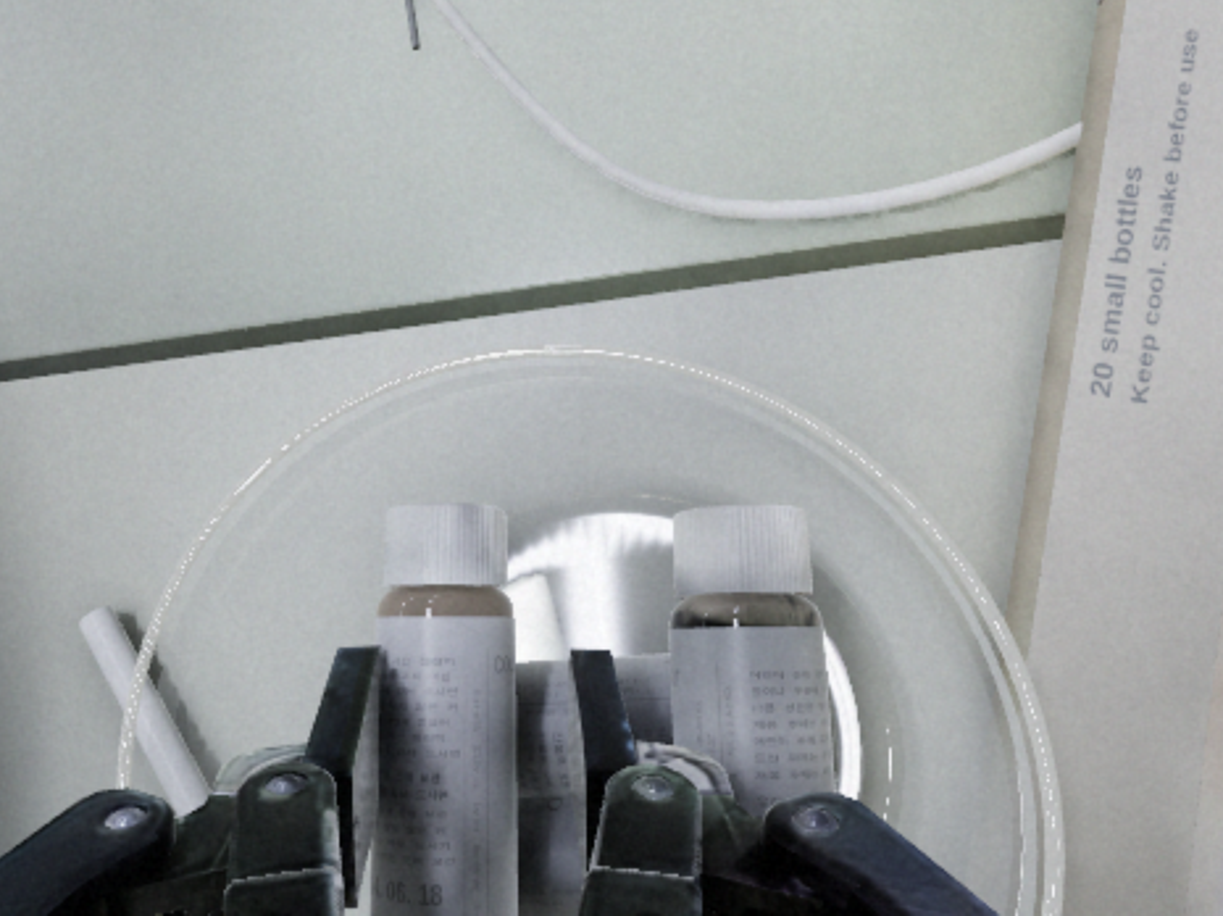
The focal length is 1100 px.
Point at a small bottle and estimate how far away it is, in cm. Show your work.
Position in the image: (469, 838)
Edges: (379, 709), (515, 709)
Span in pixels = 515 - 379 = 136 px
Physical span: about 2.2 cm
Depth = focal length * physical span / span in pixels = 1100 * 2.2 / 136 = 17.8 cm
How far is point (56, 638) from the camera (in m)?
0.247
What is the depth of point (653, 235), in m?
0.231
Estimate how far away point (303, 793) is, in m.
0.136
